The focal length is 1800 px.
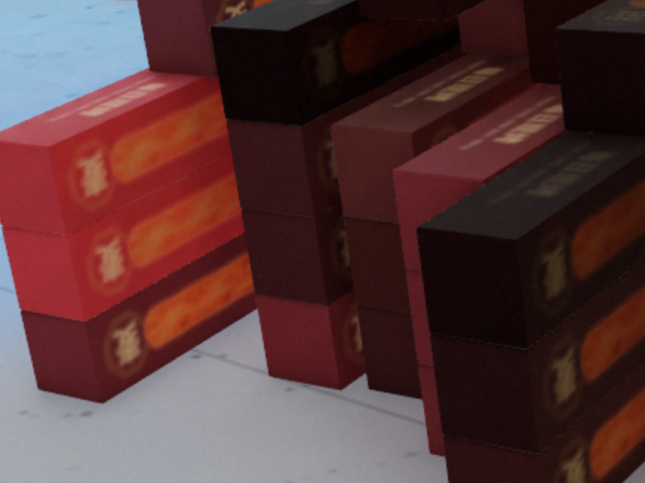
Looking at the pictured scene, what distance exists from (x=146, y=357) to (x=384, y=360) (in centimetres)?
17.4

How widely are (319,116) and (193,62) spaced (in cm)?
15.2

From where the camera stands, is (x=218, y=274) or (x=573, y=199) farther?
(x=218, y=274)

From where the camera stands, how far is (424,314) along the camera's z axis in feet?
3.275

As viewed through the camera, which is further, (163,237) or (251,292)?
(251,292)

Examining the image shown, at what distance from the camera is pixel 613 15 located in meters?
0.988

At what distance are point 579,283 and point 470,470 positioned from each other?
0.112 m

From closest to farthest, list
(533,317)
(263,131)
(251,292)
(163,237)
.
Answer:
(533,317), (263,131), (163,237), (251,292)

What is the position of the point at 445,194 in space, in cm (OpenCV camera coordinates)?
(6.5, -2.5, 95.8)

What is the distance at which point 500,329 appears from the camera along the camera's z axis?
87.9 cm

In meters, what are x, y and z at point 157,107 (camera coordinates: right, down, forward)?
(-0.105, -0.086, 1.175)

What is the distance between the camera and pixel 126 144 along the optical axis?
1156mm

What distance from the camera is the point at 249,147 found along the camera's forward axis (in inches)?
43.37

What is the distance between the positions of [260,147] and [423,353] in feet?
0.573

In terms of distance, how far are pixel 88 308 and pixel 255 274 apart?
107mm

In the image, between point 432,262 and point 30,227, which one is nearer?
point 432,262

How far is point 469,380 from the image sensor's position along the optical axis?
0.903m

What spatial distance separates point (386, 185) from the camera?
1.057 meters

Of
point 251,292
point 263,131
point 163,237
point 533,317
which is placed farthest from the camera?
point 251,292

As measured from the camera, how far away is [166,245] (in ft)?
3.923

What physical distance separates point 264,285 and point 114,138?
0.131 metres

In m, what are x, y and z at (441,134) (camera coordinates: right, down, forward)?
(0.069, -0.063, 1.056)

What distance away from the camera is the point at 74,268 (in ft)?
3.712
